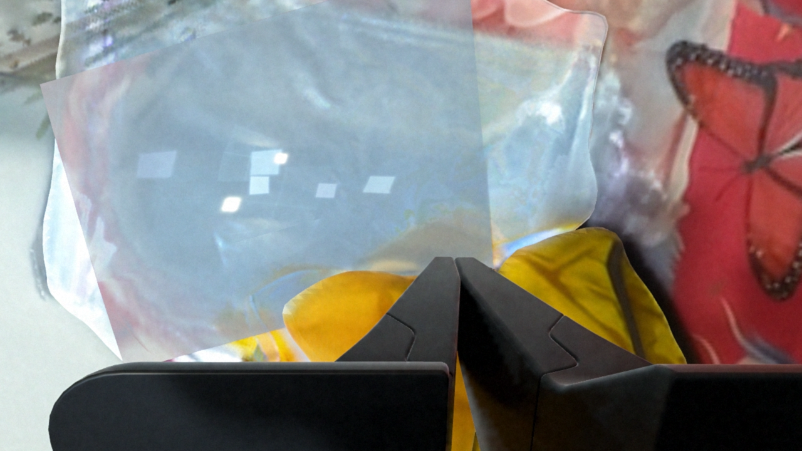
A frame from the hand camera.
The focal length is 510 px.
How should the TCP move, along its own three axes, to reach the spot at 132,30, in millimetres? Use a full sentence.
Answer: Go 162 mm to the left, 45 mm up and 208 mm forward.
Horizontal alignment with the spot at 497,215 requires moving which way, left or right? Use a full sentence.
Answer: Relative to the end effector, the spot at 497,215 falls on the right.
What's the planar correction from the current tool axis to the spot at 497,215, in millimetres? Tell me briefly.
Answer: Move 40 mm to the right and 48 mm down.
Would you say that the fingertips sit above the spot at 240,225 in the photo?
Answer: No.
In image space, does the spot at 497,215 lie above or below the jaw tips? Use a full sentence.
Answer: The spot at 497,215 appears above the jaw tips in the 2D image.
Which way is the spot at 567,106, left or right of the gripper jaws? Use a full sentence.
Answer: Horizontally, the spot at 567,106 is offset from the gripper to the right.
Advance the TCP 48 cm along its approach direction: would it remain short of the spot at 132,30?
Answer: no
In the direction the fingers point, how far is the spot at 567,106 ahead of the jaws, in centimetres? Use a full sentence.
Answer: The spot at 567,106 lies ahead of the gripper tips, along the gripper axis, by 16.9 cm.
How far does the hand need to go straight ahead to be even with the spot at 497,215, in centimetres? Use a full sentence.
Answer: Depth-wise, along the approach, the spot at 497,215 lies in front of the fingers by 15.9 cm.
